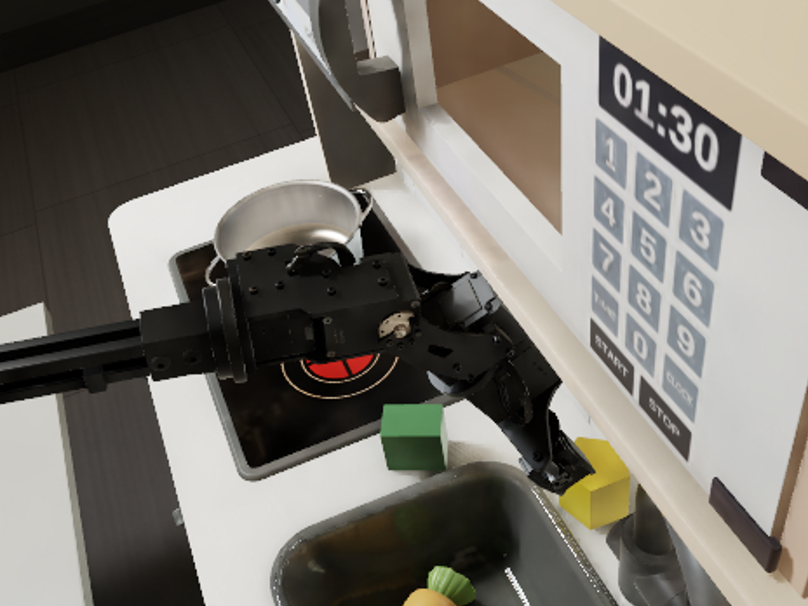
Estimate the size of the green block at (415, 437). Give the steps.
Physical span ≈ 4.4 cm
Edges: (380, 437), (447, 437)
Span in the image = 447 − 380 = 67 px
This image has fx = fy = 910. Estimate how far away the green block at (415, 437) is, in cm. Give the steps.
Depth = focal length × physical span ÷ span in the image = 910 × 4.4 ÷ 67 = 59.8 cm
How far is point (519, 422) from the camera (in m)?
0.449
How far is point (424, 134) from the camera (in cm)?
38.8
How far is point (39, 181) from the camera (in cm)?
206.0
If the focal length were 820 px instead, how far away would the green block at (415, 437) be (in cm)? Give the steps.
Depth = focal length × physical span ÷ span in the image = 820 × 4.4 ÷ 67 = 53.9 cm
